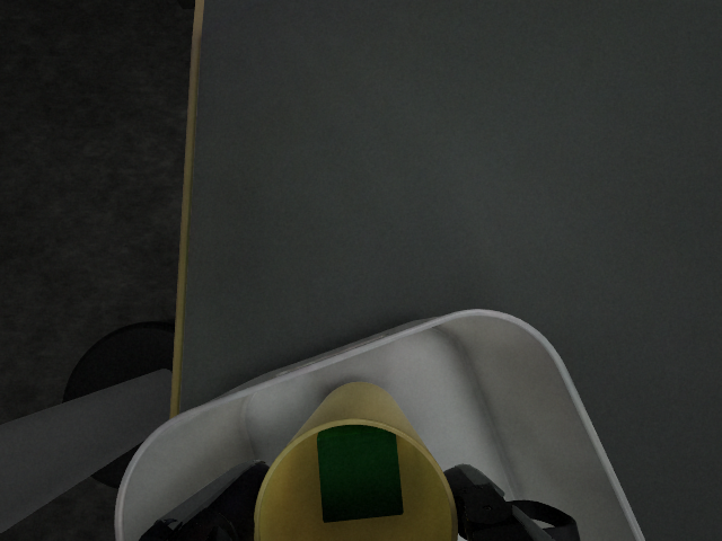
Report the depth value at pixel (584, 401).
Options: 5 in | 8 in
8 in
Depth estimate for pixel (551, 425), please.
Options: 17 in | 6 in | 10 in | 29 in
6 in
Which sits closer to the camera, pixel (164, 330) or pixel (159, 481), in this frame?
Options: pixel (159, 481) | pixel (164, 330)
pixel (159, 481)
Could you estimate how far pixel (193, 204) is from the camera?
Options: 9 in | 5 in
9 in
What's the distance to pixel (228, 149) from the camera position?
Options: 9 in | 18 in | 36 in | 5 in
9 in
Checking: how far is pixel (373, 448) from my camera right now?
Options: 19 in | 10 in | 5 in | 36 in
5 in
I need the actual distance from pixel (551, 425) to pixel (584, 401), not the on-screen one.
Options: 2 in | 1 in | 4 in | 8 in
4 in
